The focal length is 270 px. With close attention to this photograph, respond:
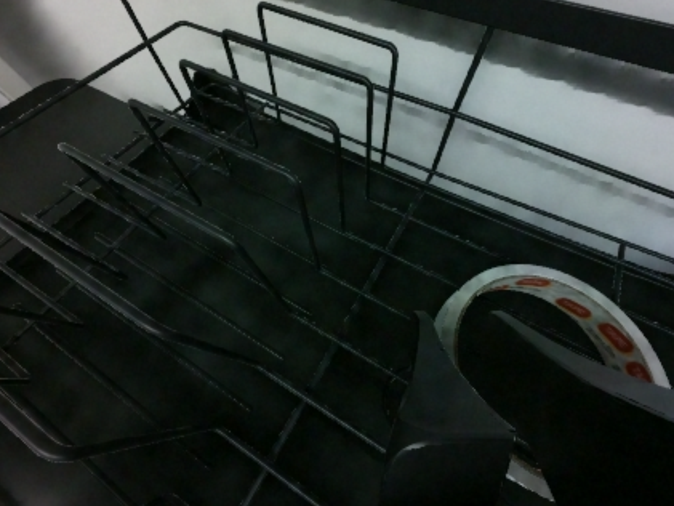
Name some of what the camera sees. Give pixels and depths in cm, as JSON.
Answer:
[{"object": "black dish rack", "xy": [212, 329], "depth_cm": 16.5}]

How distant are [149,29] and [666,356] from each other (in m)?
0.464

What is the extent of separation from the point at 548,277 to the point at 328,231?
128 mm

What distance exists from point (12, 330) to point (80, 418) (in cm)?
7.6

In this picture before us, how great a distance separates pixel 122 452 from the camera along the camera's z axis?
140 millimetres

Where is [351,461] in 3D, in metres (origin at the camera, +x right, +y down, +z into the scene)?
(0.008, 0.103, 0.134)

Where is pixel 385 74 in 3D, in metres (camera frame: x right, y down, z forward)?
(0.032, -0.116, 0.174)

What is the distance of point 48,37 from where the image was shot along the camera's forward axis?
0.386 m

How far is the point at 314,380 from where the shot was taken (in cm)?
12.9

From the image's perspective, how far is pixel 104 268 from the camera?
0.444 feet

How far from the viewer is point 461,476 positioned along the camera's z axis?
4.7cm

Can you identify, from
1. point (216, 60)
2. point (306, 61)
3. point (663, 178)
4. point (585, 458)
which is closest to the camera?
point (585, 458)

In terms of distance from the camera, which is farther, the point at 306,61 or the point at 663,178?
the point at 663,178

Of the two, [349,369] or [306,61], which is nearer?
[306,61]

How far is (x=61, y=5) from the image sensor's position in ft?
1.003

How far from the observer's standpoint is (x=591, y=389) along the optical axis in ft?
0.207

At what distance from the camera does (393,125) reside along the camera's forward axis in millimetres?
202

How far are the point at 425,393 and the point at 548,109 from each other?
168mm
